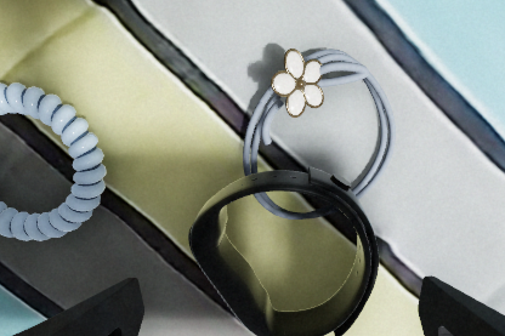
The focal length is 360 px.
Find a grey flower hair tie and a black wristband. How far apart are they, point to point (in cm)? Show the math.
Grey flower hair tie: pixel (293, 80), depth ≈ 10.3 cm
Black wristband: pixel (209, 244), depth ≈ 10.9 cm
Offset across the image ≈ 5.5 cm
Depth offset = 10.9 − 10.3 = 0.6 cm
Straight-line distance = √(offset across the image² + depth offset²) = √(5.5² + 0.6²) = 5.5 cm
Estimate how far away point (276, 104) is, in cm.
11.0
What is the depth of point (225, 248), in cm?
11.8
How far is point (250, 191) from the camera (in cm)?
10.4
